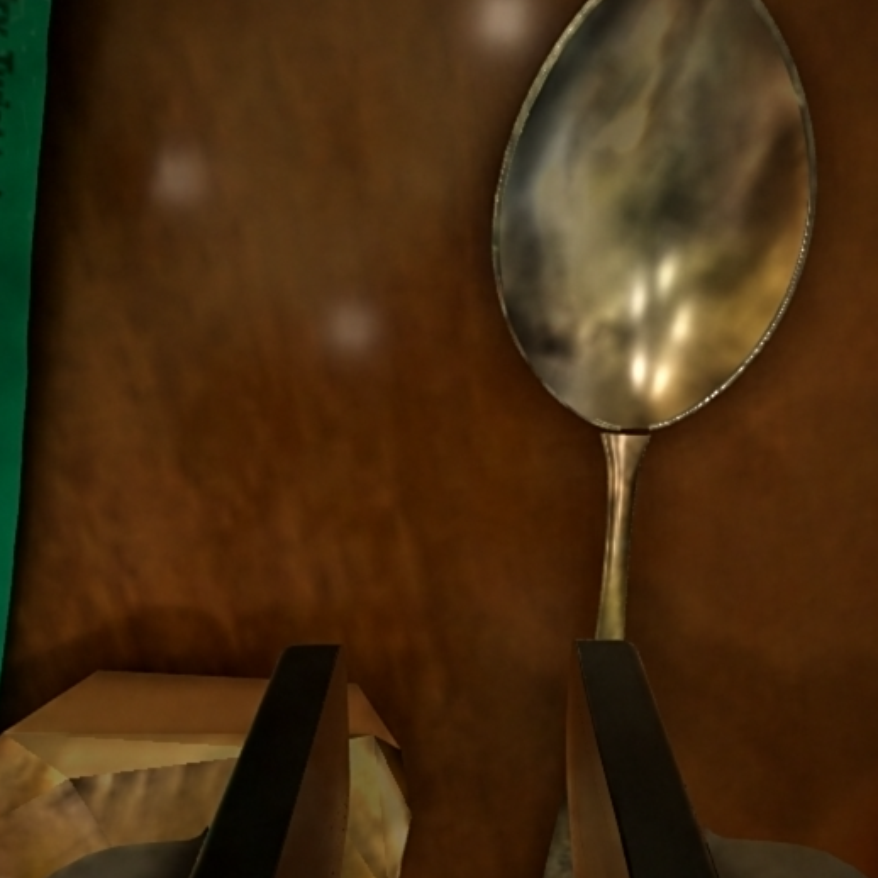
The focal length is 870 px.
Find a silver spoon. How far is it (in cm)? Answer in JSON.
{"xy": [661, 183], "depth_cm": 12.8}
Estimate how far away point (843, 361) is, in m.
0.14
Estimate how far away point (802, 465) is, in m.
0.14
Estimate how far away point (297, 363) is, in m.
0.14
